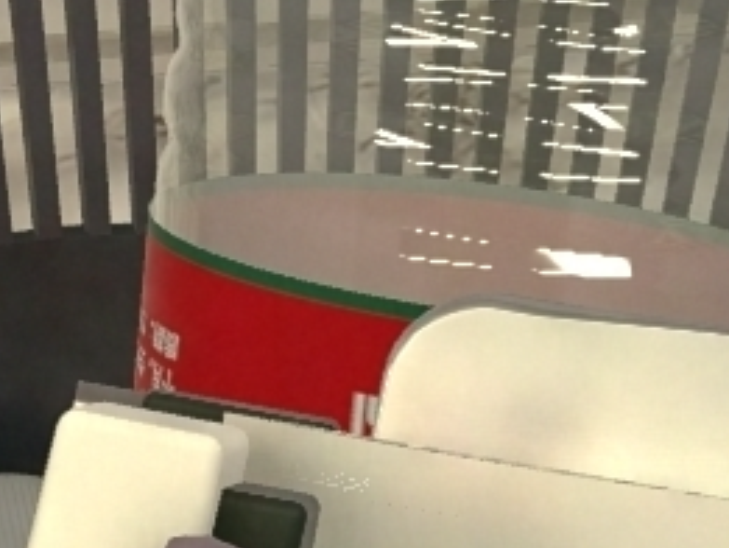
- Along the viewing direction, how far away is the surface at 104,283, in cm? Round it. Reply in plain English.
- From the viewpoint of this photo, the surface at 104,283 is 60 cm away.
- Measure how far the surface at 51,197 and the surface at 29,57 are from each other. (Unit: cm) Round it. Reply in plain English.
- Measured point to point, the surface at 51,197 and the surface at 29,57 are 3 cm apart.
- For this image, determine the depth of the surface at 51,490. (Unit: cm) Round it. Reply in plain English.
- The camera depth at the surface at 51,490 is 31 cm.
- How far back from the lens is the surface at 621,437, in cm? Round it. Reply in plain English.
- The camera is separated from the surface at 621,437 by 34 cm.
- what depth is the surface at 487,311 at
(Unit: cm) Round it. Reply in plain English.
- Judging by eye, the surface at 487,311 is 34 cm from the camera.
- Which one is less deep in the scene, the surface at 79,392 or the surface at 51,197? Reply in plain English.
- Of the surface at 79,392 and the surface at 51,197, the one in front from the camera's view is the surface at 79,392.
